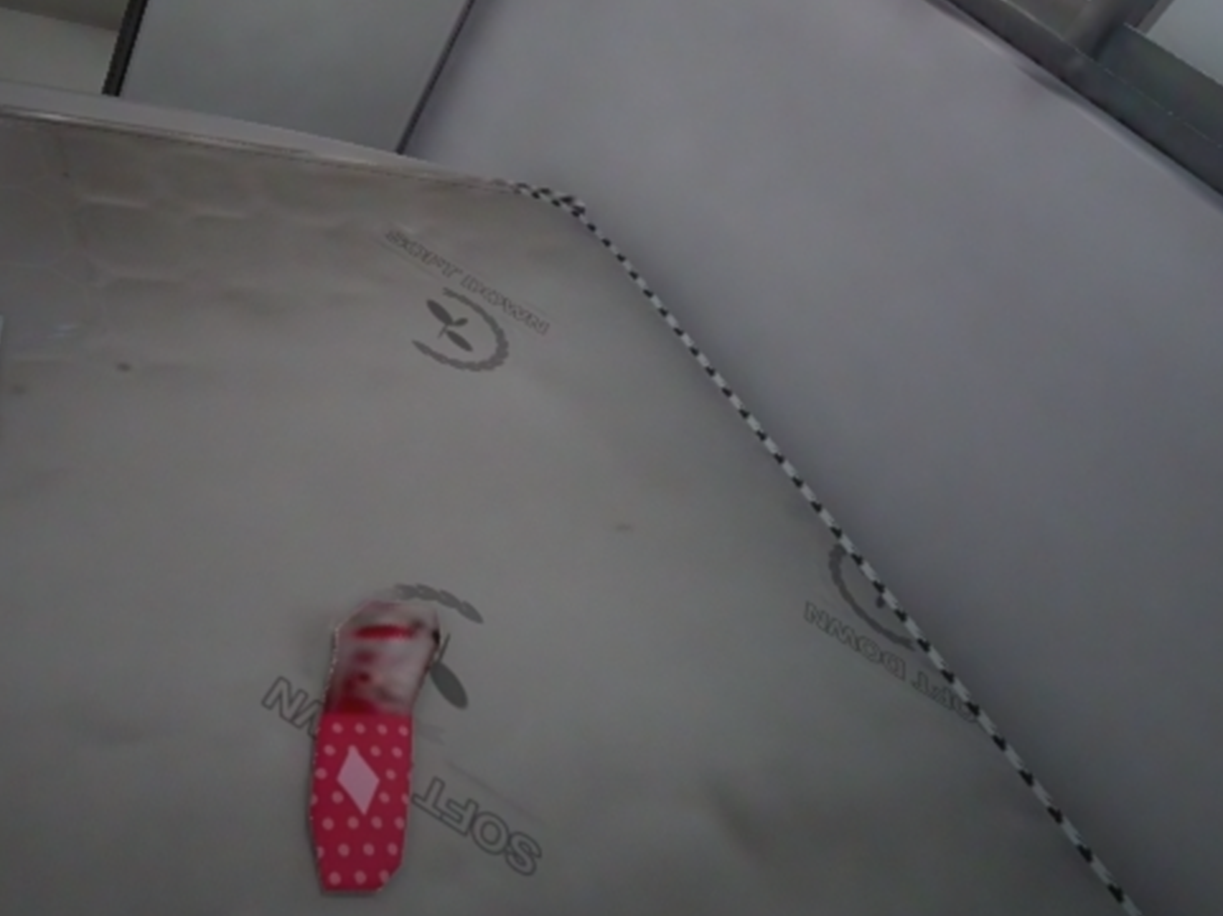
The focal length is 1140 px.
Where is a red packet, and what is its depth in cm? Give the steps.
Position in the image: (369, 673)
Opposite edges: (317, 738), (411, 754)
Apparent size = sqrt((411 - 317)**2 + (754 - 738)**2) = 95 px
True size ~ 7.3 cm
Distance = focal length * true size / apparent size = 1140 * 7.3 / 95 = 87.6 cm
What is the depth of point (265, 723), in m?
0.818
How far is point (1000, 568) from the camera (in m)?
1.207
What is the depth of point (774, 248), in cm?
147.9
